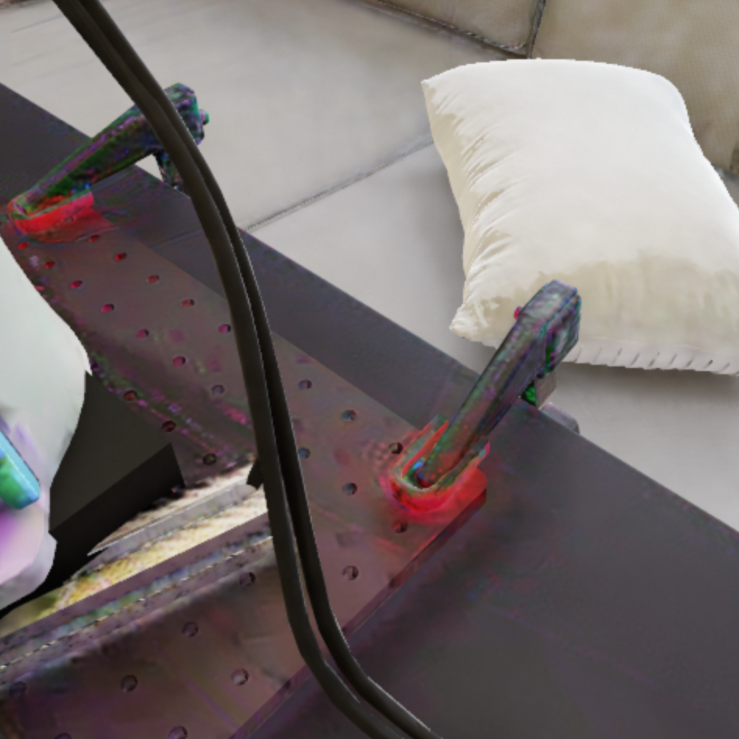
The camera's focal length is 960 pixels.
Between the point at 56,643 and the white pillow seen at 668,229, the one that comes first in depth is the point at 56,643.
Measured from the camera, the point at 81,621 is 12.4 in away.
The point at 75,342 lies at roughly 13.7 in from the camera.
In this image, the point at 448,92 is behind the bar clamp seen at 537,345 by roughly 24.5 in.
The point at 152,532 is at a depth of 12.7 in.
